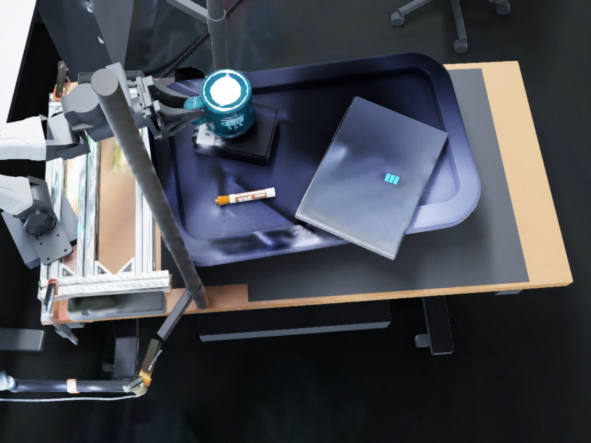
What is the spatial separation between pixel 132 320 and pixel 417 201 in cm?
119.5

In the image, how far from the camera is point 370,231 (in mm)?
1299

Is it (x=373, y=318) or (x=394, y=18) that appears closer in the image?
(x=373, y=318)

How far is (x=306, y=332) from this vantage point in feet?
7.007

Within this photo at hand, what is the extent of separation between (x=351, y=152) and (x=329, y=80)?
18.1 centimetres

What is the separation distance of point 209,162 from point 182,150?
6.2cm

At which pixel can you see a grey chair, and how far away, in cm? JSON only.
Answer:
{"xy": [460, 48], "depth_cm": 271.3}

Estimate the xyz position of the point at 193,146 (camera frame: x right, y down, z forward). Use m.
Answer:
(-0.212, -0.156, 1.385)

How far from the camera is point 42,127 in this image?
1198mm

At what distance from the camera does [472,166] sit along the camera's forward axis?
4.535ft

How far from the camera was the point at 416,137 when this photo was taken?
1385 millimetres

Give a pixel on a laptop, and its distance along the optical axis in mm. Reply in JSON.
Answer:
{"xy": [368, 191], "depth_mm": 1332}

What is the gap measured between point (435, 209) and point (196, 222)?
481mm

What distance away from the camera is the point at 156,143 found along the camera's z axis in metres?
1.358

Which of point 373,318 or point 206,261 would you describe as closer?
point 206,261

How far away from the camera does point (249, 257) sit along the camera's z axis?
1.319 metres

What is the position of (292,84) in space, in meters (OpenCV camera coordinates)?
(-0.006, -0.292, 1.423)

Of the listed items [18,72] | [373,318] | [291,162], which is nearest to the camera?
[291,162]

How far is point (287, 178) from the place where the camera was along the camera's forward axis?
1.374m
